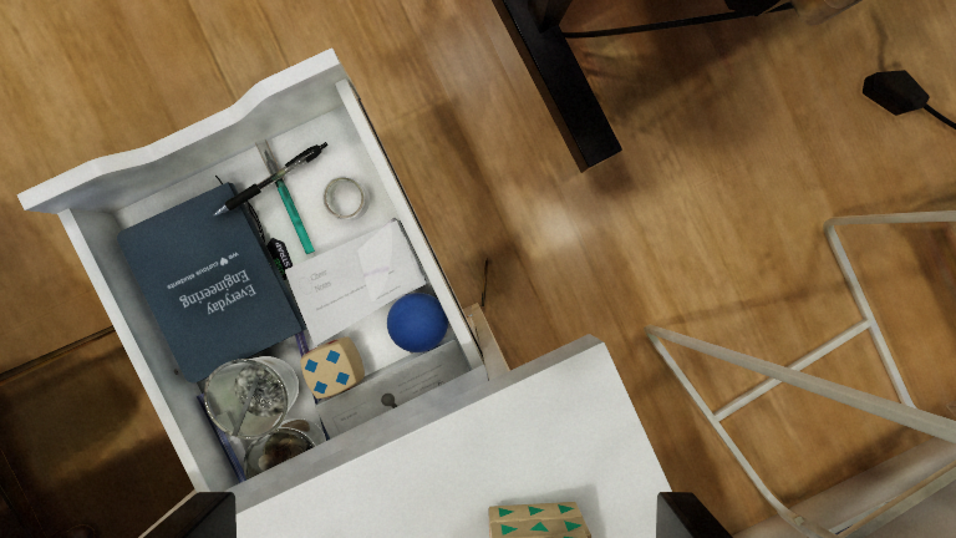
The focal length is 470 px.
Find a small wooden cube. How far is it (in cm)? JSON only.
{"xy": [335, 377], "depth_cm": 48.8}
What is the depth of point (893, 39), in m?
1.071
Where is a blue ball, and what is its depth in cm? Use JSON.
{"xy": [423, 313], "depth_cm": 48.4}
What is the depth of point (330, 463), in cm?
30.8
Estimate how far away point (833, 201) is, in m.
1.073
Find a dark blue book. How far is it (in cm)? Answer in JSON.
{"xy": [188, 297], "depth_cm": 50.7}
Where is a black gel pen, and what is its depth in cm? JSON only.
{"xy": [306, 155], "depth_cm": 52.3}
